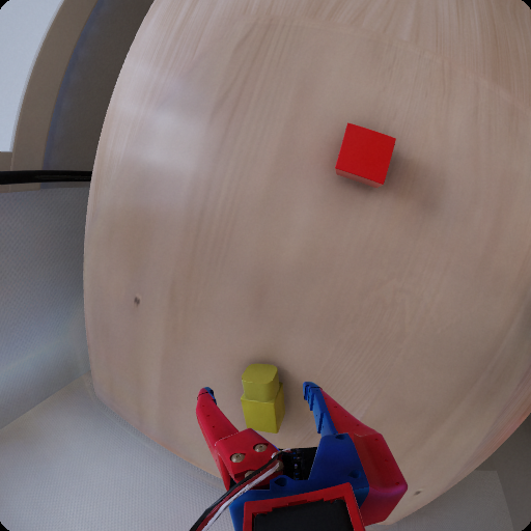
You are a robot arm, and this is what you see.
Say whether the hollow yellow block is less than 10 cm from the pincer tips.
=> Yes
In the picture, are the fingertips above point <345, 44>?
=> No.
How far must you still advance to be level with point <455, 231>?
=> 0.8 cm in the pointing direction.
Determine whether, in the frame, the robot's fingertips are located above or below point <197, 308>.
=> The robot's fingertips appear below point <197, 308> in the frame.
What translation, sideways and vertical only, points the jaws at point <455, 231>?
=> 12.7 cm to the right and 10.5 cm up, then it's aligned.
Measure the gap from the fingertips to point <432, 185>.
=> roughly 17.4 cm
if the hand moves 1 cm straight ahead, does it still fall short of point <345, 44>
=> Yes
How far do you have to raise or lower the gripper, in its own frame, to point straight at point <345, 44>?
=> That's 25.1 cm up, gripper frame.
